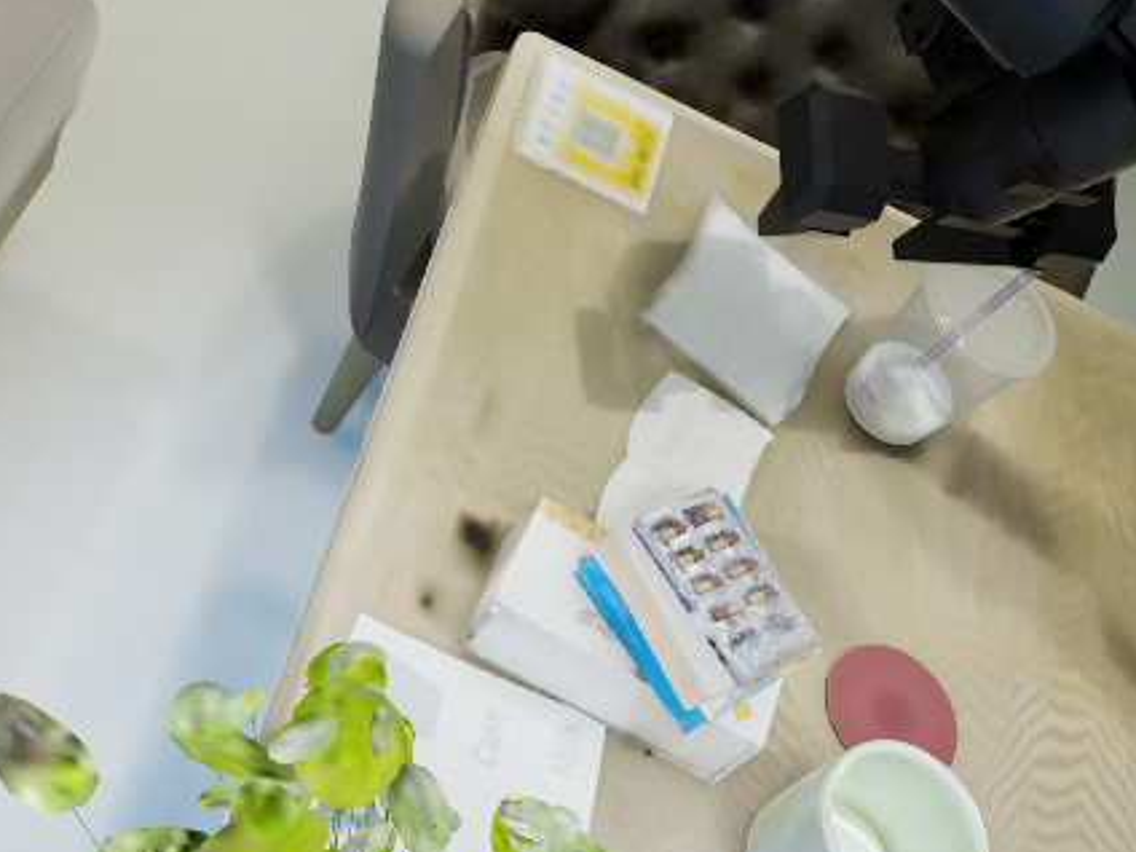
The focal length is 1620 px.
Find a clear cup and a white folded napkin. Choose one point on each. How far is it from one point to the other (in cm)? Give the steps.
Clear cup: at (888, 373), depth ≈ 101.5 cm
White folded napkin: at (719, 290), depth ≈ 105.7 cm
Gap in the image plane ≈ 11.3 cm
Depth gap = 105.7 - 101.5 = 4.2 cm
Distance = sqrt(gap in the image plane^2 + depth gap^2) = sqrt(11.3^2 + 4.2^2) = 12.1 cm
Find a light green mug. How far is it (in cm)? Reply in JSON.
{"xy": [893, 847], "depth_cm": 89.9}
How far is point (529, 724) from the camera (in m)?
0.876
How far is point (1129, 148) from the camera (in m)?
0.667
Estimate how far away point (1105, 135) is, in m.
0.666
